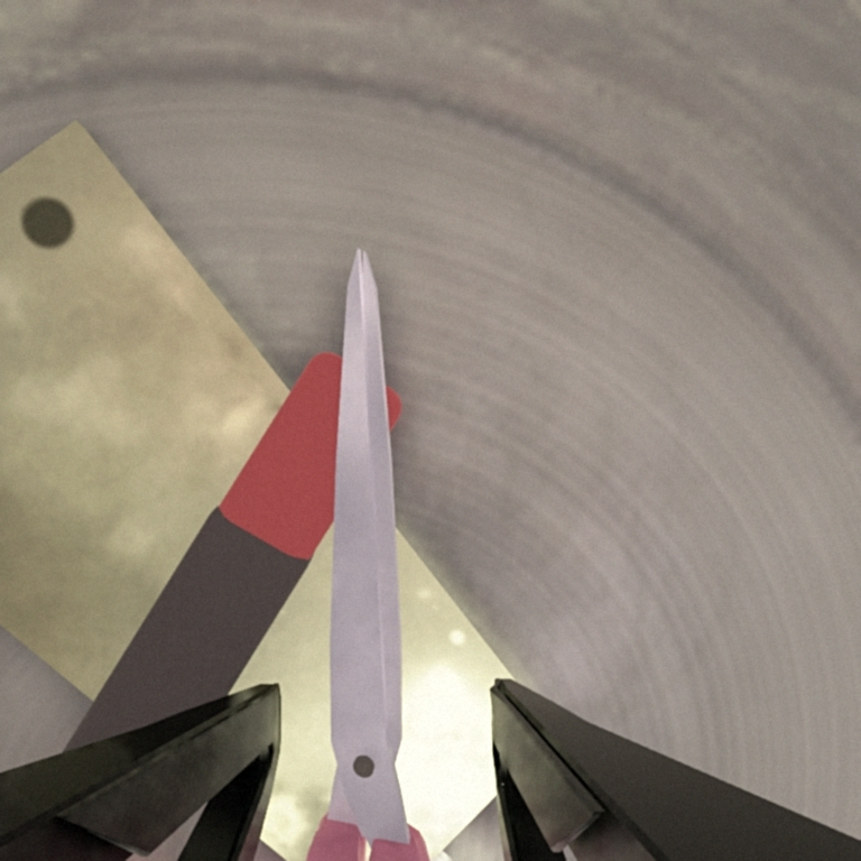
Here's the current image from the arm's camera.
Q: Which way is the spot at <466, 841> from the fingertips, left or right, and how far?
A: right 17 millimetres
Q: tcp to the spot at <270, 821> along the approach axis, how far
A: 6 millimetres
Q: vertical offset, wrist-cam image, gripper line to the spot at <270, 821>
Options: up 26 millimetres | down 26 millimetres
A: down 26 millimetres
Q: Quick one: depth of the spot at <452, 834>?
Options: 103 millimetres | 875 millimetres | 211 millimetres | 430 millimetres
A: 103 millimetres
Q: How far do the fingertips need to slide left or right to match up with the spot at <270, 821>?
Options: right 27 millimetres | left 27 millimetres
A: left 27 millimetres
